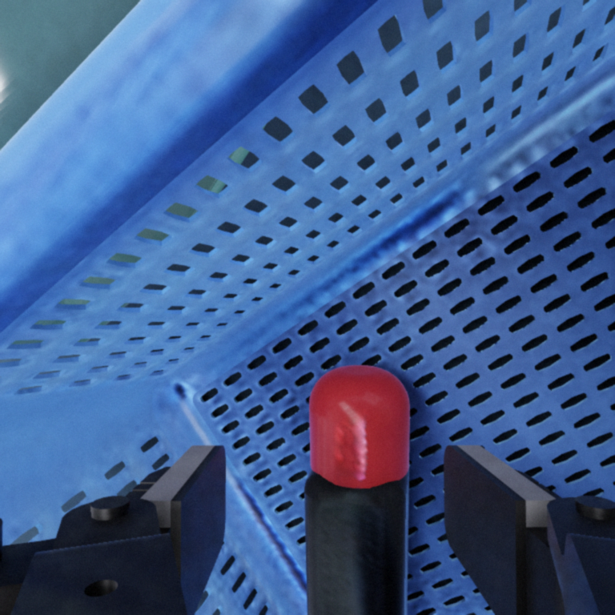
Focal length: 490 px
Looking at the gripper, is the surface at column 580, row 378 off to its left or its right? right
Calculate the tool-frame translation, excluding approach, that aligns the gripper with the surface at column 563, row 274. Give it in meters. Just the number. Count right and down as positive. (0.071, -0.052)
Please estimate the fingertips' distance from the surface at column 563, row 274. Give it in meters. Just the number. 0.096
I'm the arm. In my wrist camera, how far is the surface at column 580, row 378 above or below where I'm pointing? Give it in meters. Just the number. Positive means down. -0.021
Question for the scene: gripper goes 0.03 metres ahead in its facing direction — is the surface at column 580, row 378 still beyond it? yes
